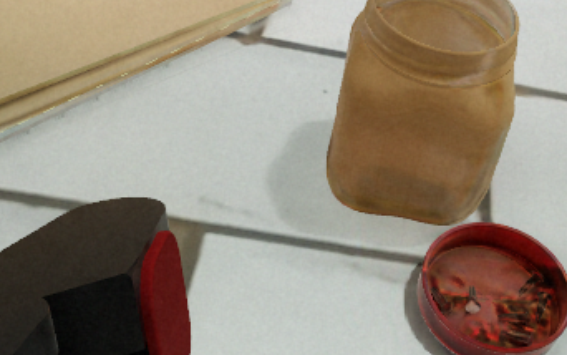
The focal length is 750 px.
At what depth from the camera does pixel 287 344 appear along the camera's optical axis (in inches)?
11.37

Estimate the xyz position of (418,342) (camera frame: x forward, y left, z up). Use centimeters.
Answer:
(29.1, -5.3, -6.5)

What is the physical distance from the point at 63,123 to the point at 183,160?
0.057 metres

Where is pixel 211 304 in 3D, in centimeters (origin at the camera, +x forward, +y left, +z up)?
(29.9, 2.7, -4.9)

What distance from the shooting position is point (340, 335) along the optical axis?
292 mm

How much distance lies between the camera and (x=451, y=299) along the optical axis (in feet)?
0.996

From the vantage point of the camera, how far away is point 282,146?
1.181 ft

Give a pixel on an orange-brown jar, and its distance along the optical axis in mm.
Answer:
[405, 135], 290 mm

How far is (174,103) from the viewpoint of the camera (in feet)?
1.230

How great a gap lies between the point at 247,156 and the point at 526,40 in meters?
0.195

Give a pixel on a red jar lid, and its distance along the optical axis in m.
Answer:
(478, 259), 0.318 m

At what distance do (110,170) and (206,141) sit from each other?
1.73 inches

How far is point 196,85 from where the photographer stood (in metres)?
0.385

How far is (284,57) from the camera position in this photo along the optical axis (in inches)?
15.97

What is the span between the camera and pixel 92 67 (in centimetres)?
37.2

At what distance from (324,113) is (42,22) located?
14.2cm
